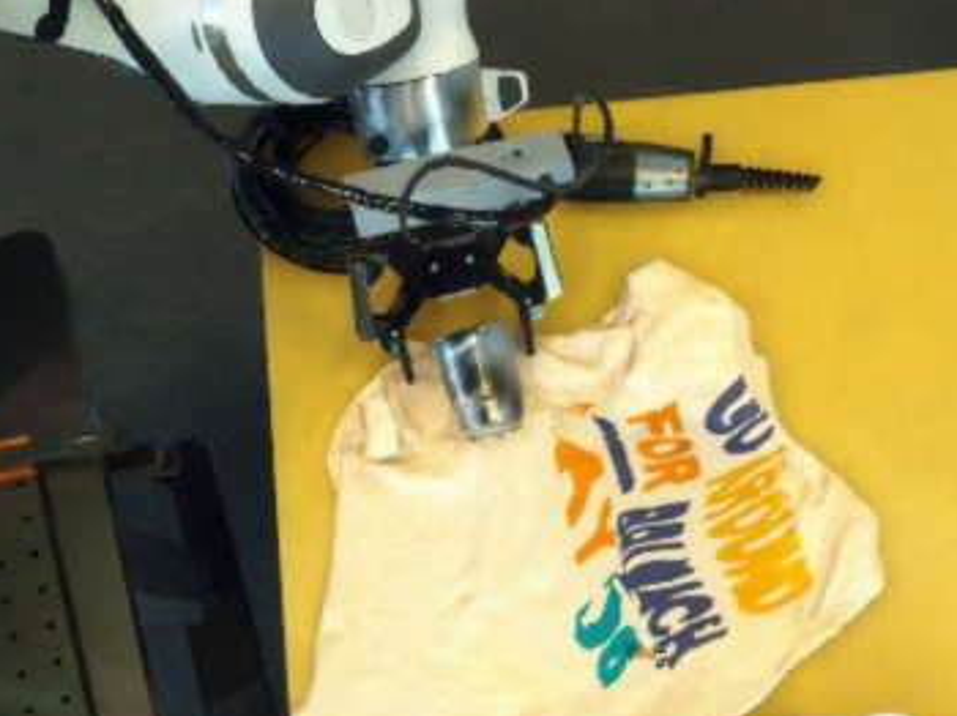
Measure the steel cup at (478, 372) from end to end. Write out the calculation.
True size: about 8.5 cm
Edge pixels: (470, 328), (492, 439)
Apparent size = sqrt((492 - 470)^2 + (439 - 328)^2) = 113 px
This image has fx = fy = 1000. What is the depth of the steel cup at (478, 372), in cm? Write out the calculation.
Depth = focal length * true size / apparent size = 1000 * 8.5 / 113 = 75.2 cm
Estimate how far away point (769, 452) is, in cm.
75.3
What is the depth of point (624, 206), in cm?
80.9
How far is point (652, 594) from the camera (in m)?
0.743
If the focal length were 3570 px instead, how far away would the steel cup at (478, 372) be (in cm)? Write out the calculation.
Depth = focal length * true size / apparent size = 3570 * 8.5 / 113 = 268.5 cm
